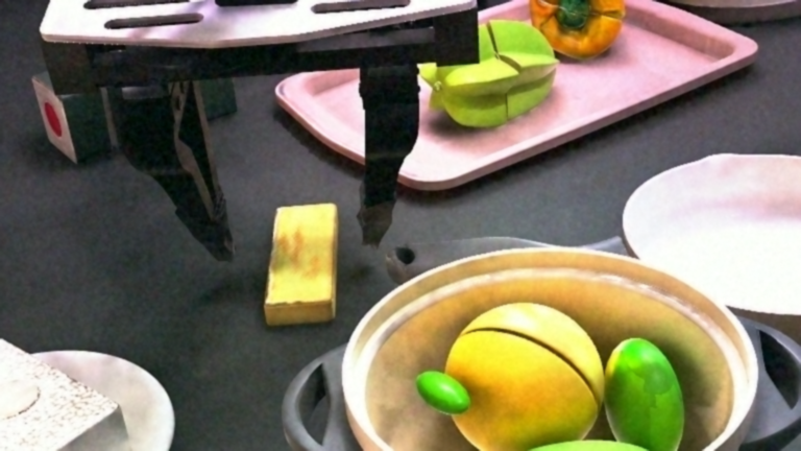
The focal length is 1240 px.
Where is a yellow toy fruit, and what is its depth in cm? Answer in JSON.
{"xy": [501, 357], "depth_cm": 36.9}
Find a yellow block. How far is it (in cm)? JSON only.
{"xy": [299, 246], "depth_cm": 50.5}
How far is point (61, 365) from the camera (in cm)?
44.9
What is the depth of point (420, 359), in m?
0.399
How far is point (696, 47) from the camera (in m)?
0.663
